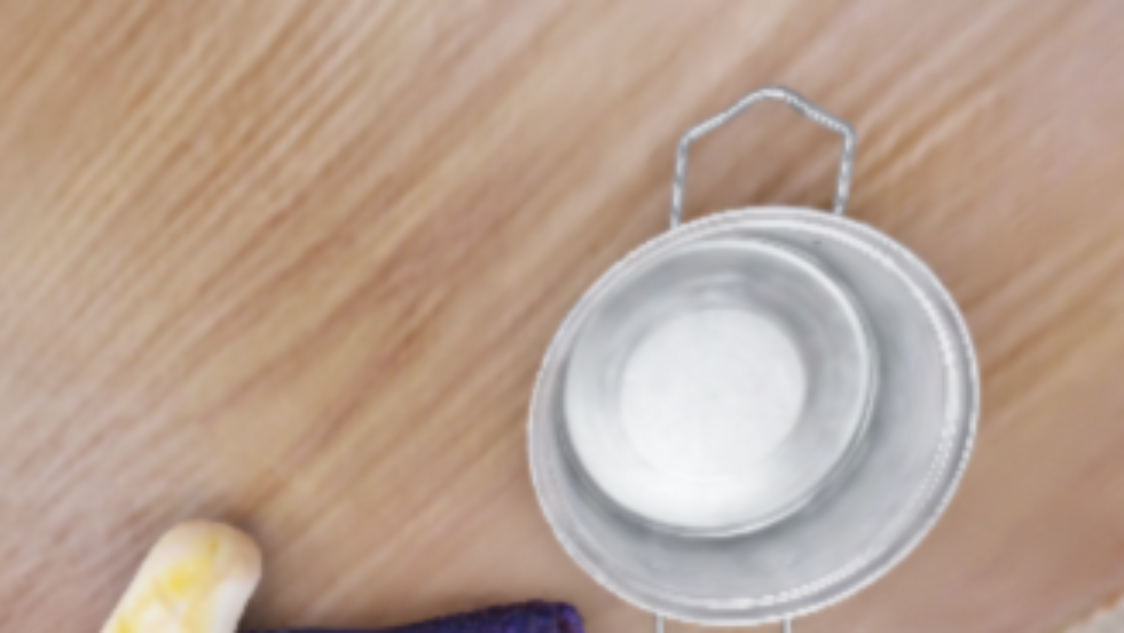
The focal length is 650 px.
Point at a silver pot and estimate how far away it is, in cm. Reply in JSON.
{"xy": [696, 459], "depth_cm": 17.9}
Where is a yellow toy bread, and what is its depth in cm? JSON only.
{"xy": [187, 596], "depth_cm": 16.9}
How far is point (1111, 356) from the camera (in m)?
0.17
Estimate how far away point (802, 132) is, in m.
0.16
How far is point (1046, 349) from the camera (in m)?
0.17
